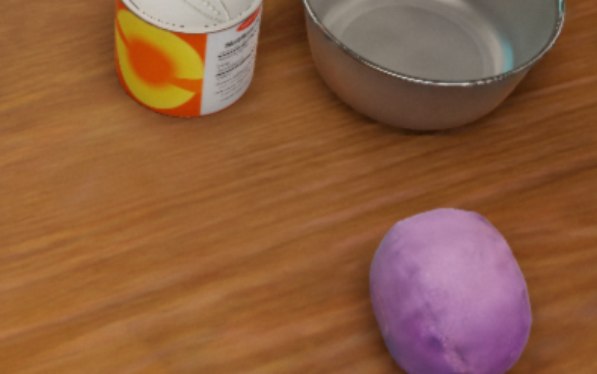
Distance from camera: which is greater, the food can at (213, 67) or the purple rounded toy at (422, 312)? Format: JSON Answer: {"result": "food can"}
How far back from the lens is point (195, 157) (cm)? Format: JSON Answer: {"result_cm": 54.6}
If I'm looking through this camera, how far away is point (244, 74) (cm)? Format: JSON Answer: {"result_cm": 55.8}
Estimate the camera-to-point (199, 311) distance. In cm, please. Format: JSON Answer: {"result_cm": 50.0}
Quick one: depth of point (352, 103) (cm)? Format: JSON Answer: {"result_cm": 56.2}
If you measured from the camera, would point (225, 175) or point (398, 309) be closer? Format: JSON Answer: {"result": "point (398, 309)"}
